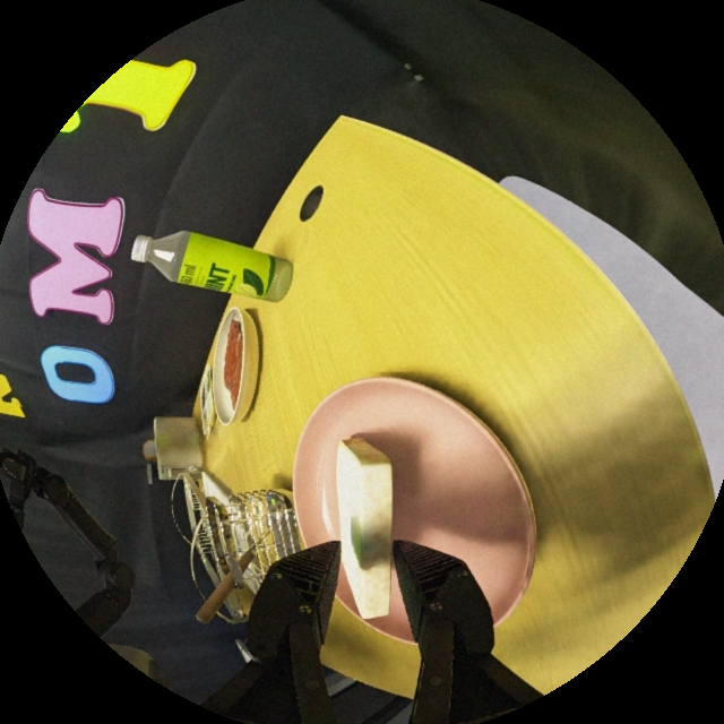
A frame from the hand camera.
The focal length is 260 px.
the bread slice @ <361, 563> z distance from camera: 0.115 m
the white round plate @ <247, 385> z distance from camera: 0.354 m
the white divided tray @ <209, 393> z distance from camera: 0.586 m
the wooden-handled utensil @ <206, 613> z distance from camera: 0.134 m
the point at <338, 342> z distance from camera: 0.246 m
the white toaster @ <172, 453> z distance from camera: 0.617 m
